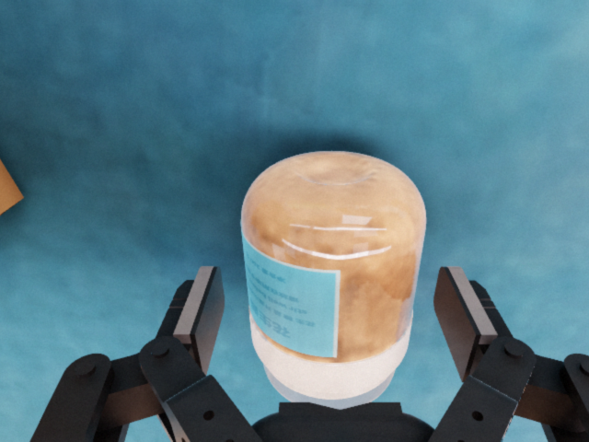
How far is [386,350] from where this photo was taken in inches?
5.92

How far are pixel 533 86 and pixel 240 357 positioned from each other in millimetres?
214

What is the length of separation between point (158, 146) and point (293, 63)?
0.07m

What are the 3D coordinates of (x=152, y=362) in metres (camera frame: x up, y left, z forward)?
(-0.039, 0.039, 0.112)

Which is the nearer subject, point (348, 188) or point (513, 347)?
point (513, 347)

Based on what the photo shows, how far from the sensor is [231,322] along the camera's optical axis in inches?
9.26

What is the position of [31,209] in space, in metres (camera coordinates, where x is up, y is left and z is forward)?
(0.006, 0.130, 0.202)

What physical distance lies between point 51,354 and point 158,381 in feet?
0.63

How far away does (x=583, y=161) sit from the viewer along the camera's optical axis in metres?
0.18

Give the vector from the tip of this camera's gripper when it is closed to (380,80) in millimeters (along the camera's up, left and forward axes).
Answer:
(81, -22, 1)

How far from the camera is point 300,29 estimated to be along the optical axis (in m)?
0.16

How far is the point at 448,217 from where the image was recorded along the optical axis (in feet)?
0.64

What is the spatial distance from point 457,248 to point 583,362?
0.10m

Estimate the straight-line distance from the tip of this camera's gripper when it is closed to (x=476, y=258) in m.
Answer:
0.09

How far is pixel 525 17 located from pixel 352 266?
12.0 cm

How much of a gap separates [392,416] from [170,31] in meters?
0.16

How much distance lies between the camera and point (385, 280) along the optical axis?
0.13m

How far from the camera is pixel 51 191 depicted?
0.20 m

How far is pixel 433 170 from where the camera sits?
182 mm

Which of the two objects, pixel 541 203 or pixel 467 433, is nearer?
pixel 467 433

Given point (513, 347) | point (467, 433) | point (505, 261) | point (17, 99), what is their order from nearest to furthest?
point (467, 433)
point (513, 347)
point (17, 99)
point (505, 261)

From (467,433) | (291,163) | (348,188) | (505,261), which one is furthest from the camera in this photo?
(505,261)

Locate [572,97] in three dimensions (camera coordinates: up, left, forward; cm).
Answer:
(5.2, -11.8, 16.3)

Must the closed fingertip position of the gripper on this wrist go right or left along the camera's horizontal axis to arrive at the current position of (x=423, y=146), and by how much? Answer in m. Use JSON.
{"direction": "right", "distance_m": 0.044}

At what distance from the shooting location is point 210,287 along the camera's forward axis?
0.460ft

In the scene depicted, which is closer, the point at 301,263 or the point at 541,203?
the point at 301,263

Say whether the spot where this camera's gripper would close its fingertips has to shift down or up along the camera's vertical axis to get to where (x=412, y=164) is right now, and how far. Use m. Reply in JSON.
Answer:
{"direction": "up", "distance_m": 0.048}
